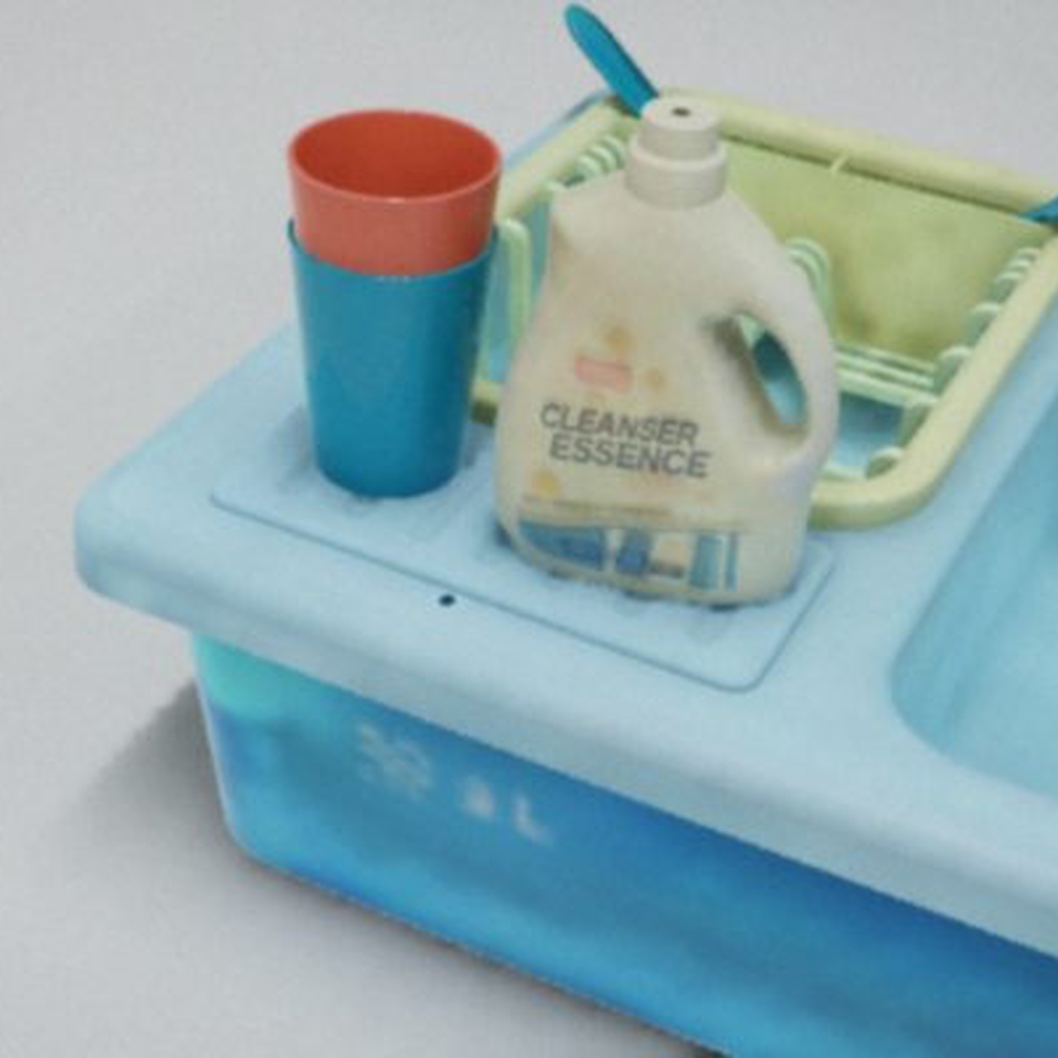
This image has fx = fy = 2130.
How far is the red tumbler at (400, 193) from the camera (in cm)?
39.3
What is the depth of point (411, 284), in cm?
39.7
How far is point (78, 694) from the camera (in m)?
0.53
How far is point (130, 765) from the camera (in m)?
0.51
